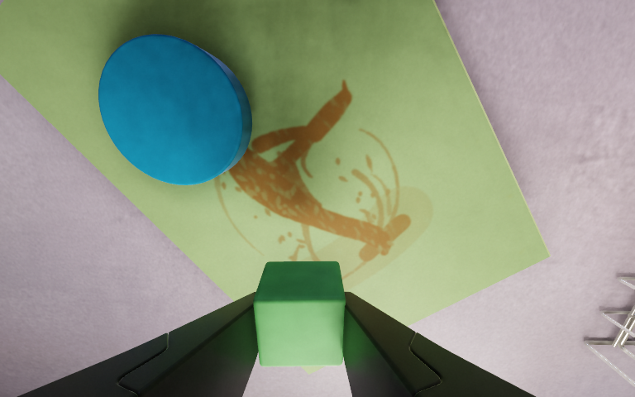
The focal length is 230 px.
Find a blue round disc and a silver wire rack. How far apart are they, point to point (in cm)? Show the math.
Blue round disc: pixel (145, 93), depth: about 8.5 cm
Silver wire rack: pixel (619, 341), depth: about 17.7 cm
Difference in the image plane: about 32.6 cm
Depth difference = 17.7 - 8.5 = 9.2 cm
Straight-line distance = sqrt(difference in the image plane^2 + depth difference^2) = sqrt(32.6^2 + 9.2^2) = 33.9 cm
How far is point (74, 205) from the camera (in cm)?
14.2
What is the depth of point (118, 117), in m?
0.088
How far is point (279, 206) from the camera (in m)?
0.115
